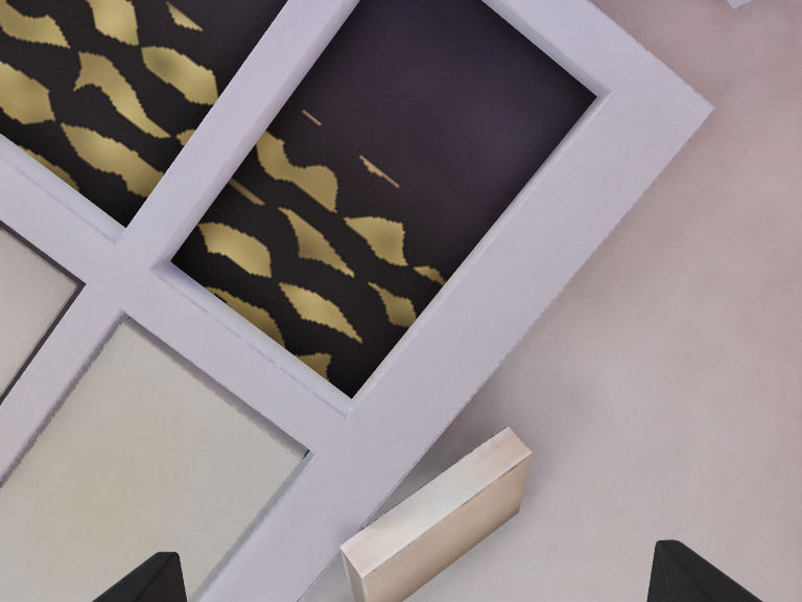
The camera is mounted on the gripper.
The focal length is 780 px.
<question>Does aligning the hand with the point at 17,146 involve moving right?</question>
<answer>no</answer>
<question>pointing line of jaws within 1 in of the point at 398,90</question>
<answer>no</answer>
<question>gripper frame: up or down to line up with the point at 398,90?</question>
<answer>up</answer>
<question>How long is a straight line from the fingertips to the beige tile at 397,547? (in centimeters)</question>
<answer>7.6 cm</answer>
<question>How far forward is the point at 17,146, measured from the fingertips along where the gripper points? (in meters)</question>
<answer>0.097 m</answer>
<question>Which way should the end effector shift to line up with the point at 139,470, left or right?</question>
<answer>left</answer>
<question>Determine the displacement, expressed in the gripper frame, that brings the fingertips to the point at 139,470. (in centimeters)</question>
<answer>left: 6.5 cm, then down: 3.2 cm, then forward: 6.7 cm</answer>
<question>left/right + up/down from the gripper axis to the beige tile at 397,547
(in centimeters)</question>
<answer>left: 0.4 cm, then down: 4.7 cm</answer>
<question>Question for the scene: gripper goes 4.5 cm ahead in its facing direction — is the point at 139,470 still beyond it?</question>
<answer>yes</answer>
